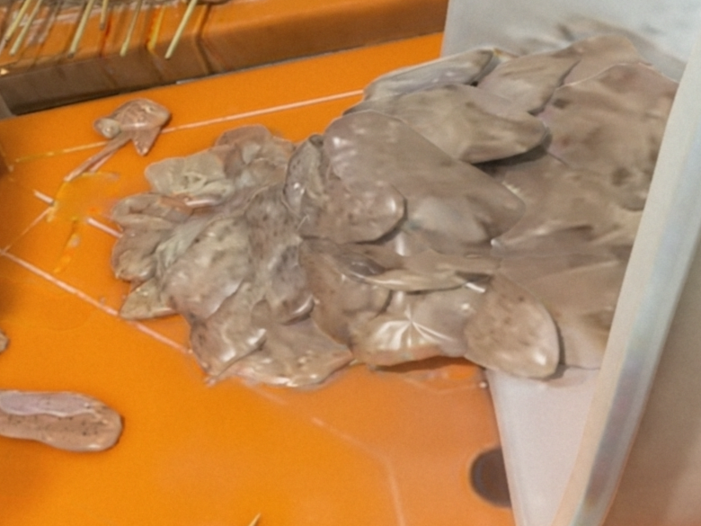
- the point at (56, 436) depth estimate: 64.0 cm.
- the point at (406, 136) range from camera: 63.7 cm.
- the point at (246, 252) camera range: 68.4 cm.
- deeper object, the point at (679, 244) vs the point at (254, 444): The point at (254, 444).
